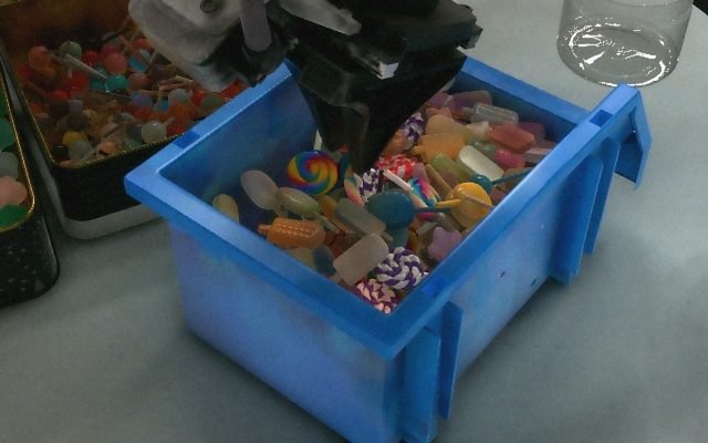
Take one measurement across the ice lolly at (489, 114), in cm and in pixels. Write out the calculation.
Real size ≈ 3.2 cm
Endpoints: (461, 112), (518, 117)
Size in the image = sqrt((518 - 461)^2 + (117 - 112)^2) = 57 px
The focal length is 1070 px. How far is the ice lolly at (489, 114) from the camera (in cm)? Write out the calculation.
Distance = focal length * real size / size in the image = 1070 * 3.2 / 57 = 60.1 cm
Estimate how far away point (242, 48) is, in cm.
37.1
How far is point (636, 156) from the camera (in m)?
0.594
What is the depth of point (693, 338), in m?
0.557
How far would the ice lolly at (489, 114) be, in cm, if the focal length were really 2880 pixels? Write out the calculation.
Distance = focal length * real size / size in the image = 2880 * 3.2 / 57 = 161.7 cm
